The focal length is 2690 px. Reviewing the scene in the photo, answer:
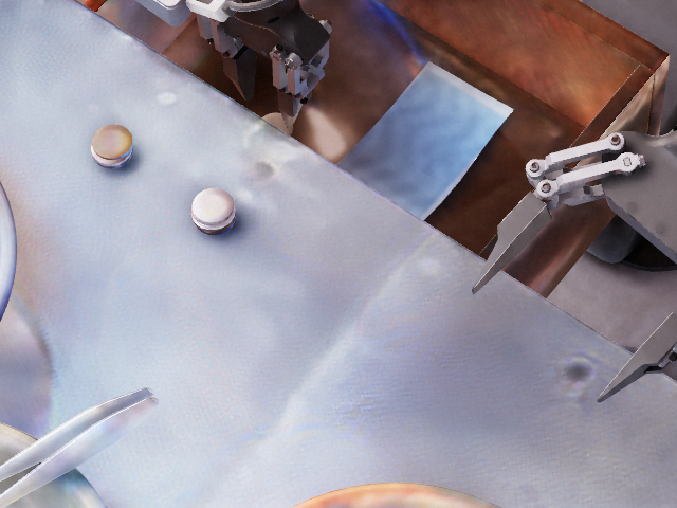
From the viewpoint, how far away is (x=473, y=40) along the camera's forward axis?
1.853m

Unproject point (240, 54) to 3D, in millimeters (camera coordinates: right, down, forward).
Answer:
(-65, -132, 1781)

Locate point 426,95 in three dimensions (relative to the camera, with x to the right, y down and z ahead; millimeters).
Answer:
(61, -109, 1851)

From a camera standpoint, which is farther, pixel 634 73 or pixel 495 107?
pixel 495 107

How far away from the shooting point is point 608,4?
2.006m

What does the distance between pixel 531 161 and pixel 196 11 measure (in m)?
0.263

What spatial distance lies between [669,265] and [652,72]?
0.346 meters

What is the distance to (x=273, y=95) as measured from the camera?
1861mm

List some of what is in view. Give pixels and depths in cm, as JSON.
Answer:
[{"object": "small white disc", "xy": [212, 205], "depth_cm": 158.7}, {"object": "pale blue rectangular sheet", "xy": [414, 177], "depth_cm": 181.5}]

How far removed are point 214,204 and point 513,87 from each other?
345 mm

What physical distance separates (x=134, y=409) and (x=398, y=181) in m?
0.453

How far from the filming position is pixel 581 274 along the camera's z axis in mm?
2052

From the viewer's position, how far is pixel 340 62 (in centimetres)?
187.3

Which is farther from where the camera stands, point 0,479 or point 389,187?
point 389,187

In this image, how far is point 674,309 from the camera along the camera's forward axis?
203.6 centimetres

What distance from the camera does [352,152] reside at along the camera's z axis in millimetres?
1826

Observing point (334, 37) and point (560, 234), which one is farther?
point (334, 37)

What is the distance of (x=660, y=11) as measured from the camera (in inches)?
78.38
